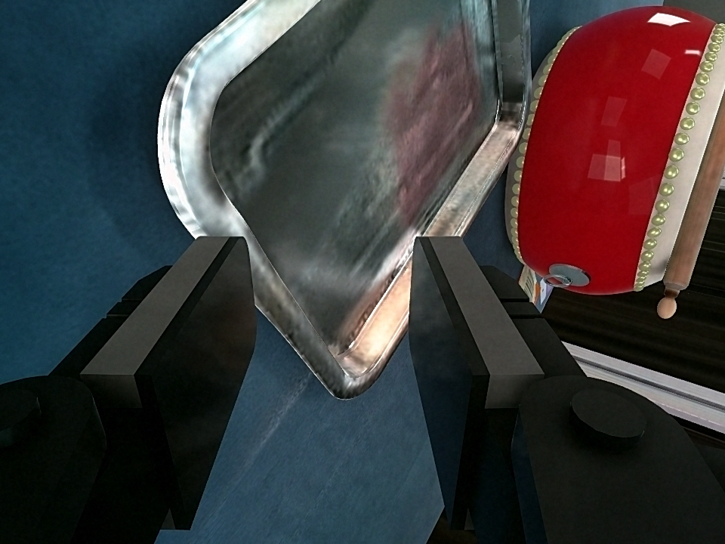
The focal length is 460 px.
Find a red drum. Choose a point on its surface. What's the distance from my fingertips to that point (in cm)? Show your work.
Where the fingertips would meet: at (329, 306), depth ≈ 7.4 cm
Red drum: at (651, 87), depth ≈ 29.4 cm
Forward = object depth − fingertip depth = 29.4 − 7.4 = 22.0 cm
Right of the fingertips ≈ 19.6 cm
Down from the fingertips ≈ -12.5 cm
Total distance = √(forward² + right² + down²) = √(22.0² + 19.6² + (-12.5)²) = 32.0 cm
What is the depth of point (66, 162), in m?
0.114
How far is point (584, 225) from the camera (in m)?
0.327
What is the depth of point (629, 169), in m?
0.300
